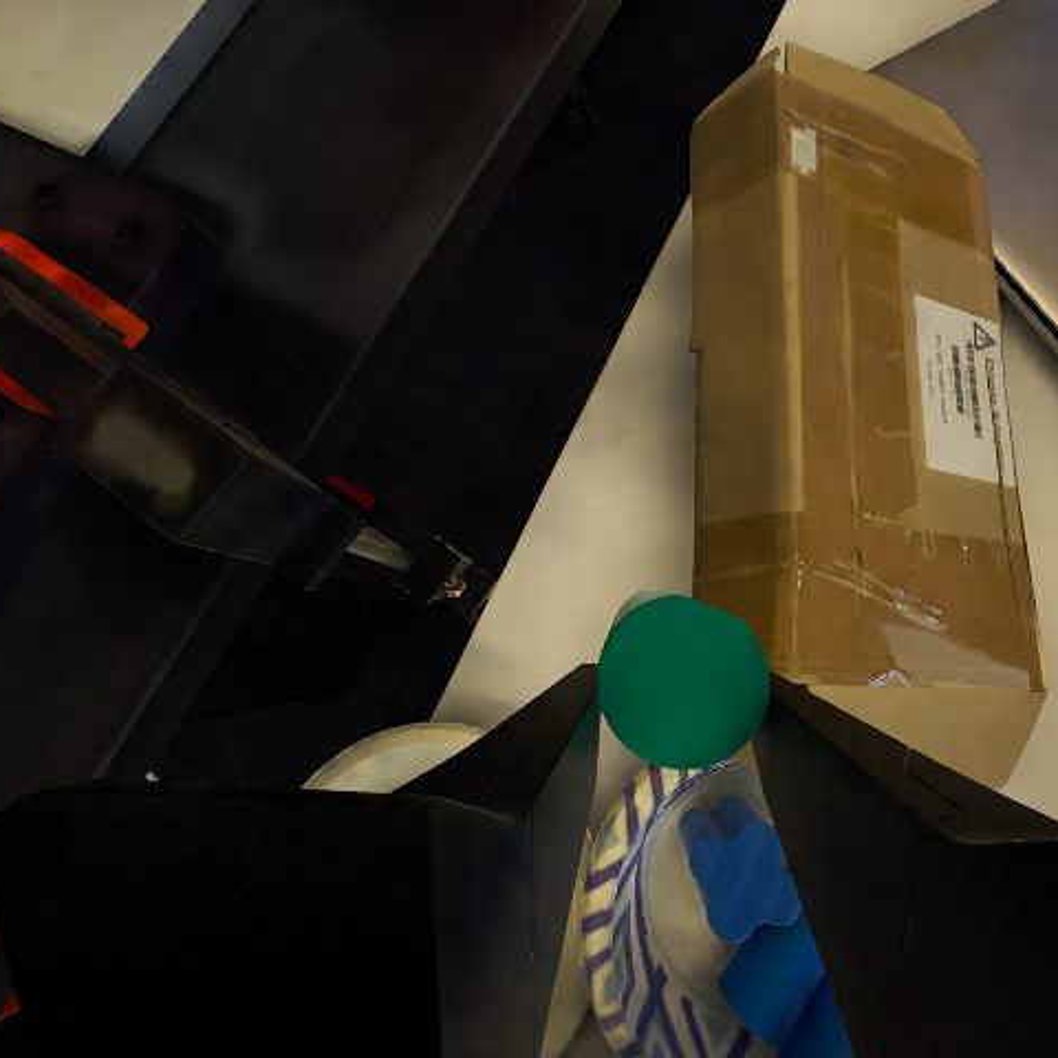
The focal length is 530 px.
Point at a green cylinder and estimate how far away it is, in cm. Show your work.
Location: (668, 649)
Edge pixels: (602, 652), (762, 717)
Apparent size = sqrt((762 - 602)^2 + (717 - 652)^2) = 173 px
Actual size: about 2.9 cm
Depth = focal length * actual size / apparent size = 530 * 2.9 / 173 = 8.9 cm
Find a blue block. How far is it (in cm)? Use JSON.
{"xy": [754, 898], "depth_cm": 19.4}
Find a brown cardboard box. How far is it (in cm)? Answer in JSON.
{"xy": [924, 607], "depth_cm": 18.5}
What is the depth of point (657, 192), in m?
1.19
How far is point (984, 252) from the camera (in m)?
0.24
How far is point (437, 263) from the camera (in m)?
0.14
